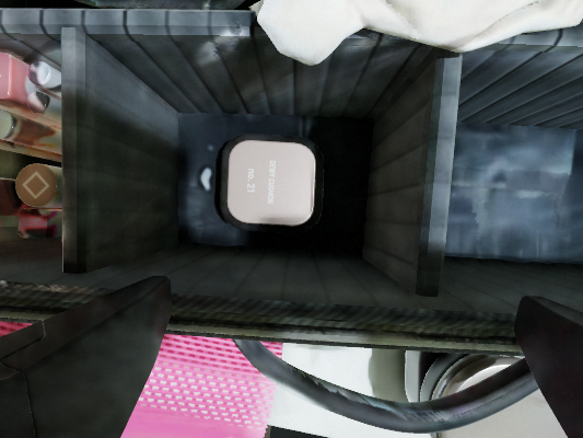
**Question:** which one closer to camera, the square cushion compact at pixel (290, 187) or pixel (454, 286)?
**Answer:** Pixel (454, 286)

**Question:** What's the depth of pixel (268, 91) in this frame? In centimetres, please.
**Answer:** Around 23.2 cm

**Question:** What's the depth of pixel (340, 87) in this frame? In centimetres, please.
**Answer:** Around 21.8 cm

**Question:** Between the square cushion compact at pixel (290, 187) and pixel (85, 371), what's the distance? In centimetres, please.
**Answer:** Around 19.9 cm

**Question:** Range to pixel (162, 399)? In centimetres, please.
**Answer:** Around 28.5 cm

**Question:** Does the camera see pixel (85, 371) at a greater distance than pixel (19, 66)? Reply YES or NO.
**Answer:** NO

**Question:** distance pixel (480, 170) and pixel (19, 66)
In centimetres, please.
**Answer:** Around 26.0 cm

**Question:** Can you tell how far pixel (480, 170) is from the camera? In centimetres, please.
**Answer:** Around 28.5 cm

